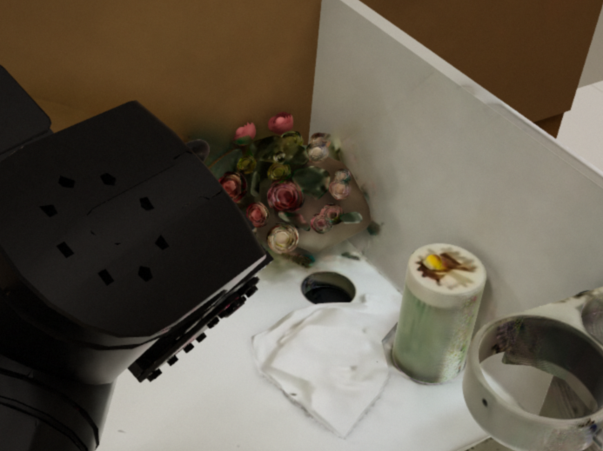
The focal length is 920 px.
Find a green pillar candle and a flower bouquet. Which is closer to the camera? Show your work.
Green pillar candle: at (456, 288), depth: about 76.0 cm
Flower bouquet: at (295, 200), depth: about 85.0 cm
Compare the depths: 76.0 < 85.0
Answer: green pillar candle
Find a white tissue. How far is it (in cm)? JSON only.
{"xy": [331, 361], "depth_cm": 80.5}
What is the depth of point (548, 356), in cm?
60.0
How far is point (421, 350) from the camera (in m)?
0.800
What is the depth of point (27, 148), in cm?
30.2
